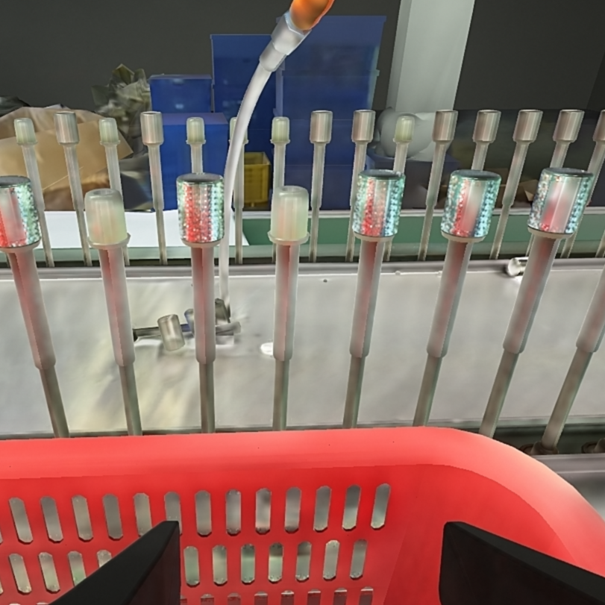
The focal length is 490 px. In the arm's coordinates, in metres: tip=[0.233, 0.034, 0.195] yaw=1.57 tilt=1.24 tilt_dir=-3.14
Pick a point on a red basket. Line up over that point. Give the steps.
Red basket: pixel (221, 462)
Where the gripper would land: below the image
Error right in the image ≈ -0.018 m
Error up in the image ≈ 0.101 m
Image right, in the arm's axes = (cos(yaw), sin(yaw)) = (cos(1.57), sin(1.57)) = (0.001, 1.000)
Image up, in the arm's axes = (-sin(yaw), cos(yaw)) = (-1.000, 0.001)
Move = error right * image right + error up * image up = -0.018 * (0.001, 1.000) + 0.101 * (-1.000, 0.001) = (-0.101, -0.018) m
Target = tip + move = (0.233, 0.034) + (-0.101, -0.018) = (0.132, 0.016) m
Length of the move = sqrt((-0.101)^2 + (-0.018)^2) = 0.103 m
Lined up before moving (within 0.02 m)? 0.103 >= 0.02, so no
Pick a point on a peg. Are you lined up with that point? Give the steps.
Peg: pixel (104, 212)
Where the gripper would land: below the image
Error right in the image ≈ -0.082 m
Error up in the image ≈ 0.201 m
Image right, in the arm's axes = (cos(yaw), sin(yaw)) = (cos(1.57), sin(1.57)) = (0.001, 1.000)
Image up, in the arm's axes = (-sin(yaw), cos(yaw)) = (-1.000, 0.001)
Move = error right * image right + error up * image up = -0.082 * (0.001, 1.000) + 0.201 * (-1.000, 0.001) = (-0.201, -0.082) m
Target = tip + move = (0.233, 0.034) + (-0.201, -0.082) = (0.032, -0.048) m
Length of the move = sqrt((-0.201)^2 + (-0.082)^2) = 0.217 m
Lined up (within 0.02 m)? 0.217 >= 0.02, so no
